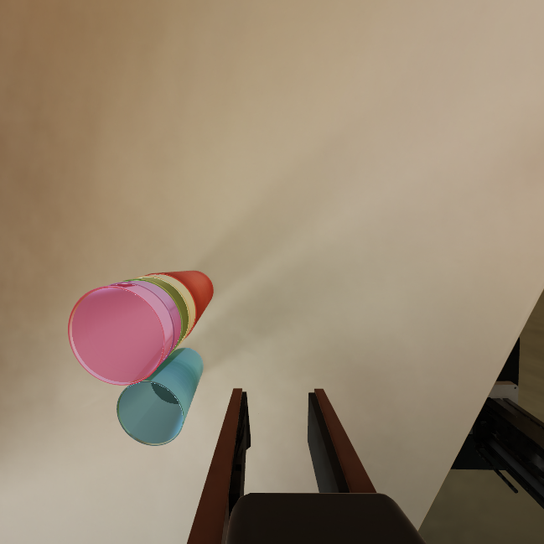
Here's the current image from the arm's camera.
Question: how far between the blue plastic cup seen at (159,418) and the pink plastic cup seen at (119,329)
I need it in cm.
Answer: About 14.1cm.

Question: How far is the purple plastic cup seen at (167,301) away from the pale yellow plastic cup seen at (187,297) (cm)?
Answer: approx 2.8cm

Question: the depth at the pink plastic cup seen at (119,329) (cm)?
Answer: Approximately 17.0cm.

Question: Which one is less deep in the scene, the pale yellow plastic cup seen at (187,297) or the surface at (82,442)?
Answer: The pale yellow plastic cup seen at (187,297) is nearer.

